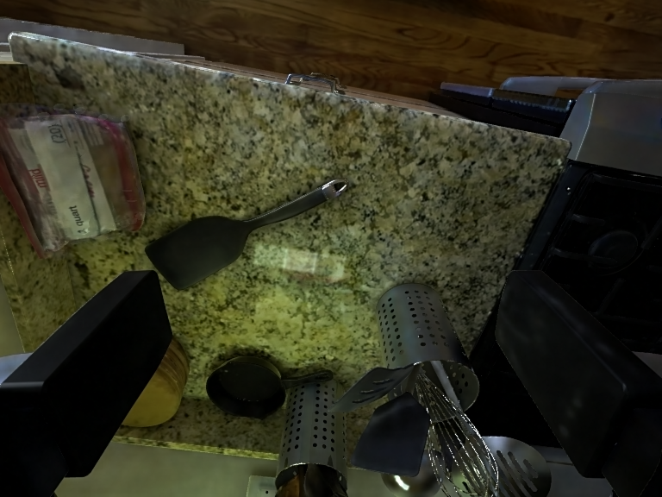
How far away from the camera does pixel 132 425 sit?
0.659m

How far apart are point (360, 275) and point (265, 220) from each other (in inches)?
7.31

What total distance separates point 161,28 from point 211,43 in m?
0.174

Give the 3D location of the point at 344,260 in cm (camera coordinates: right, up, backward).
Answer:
(2.2, -1.9, -57.5)

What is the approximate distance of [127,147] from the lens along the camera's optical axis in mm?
471

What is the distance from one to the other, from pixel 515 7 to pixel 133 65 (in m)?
1.270

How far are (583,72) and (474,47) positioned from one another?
1.356ft

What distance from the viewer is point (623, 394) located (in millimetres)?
51

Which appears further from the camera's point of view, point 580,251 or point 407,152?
point 580,251

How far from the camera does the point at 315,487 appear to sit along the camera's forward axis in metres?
0.509

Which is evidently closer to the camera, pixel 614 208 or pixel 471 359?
pixel 614 208

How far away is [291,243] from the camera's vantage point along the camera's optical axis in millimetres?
563

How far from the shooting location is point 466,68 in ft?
4.095

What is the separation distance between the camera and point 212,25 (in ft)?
3.934

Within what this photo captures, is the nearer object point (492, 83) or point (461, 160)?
point (461, 160)

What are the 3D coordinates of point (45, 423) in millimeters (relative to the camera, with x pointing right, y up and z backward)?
(-43, -27, -52)

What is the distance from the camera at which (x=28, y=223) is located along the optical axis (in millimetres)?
448
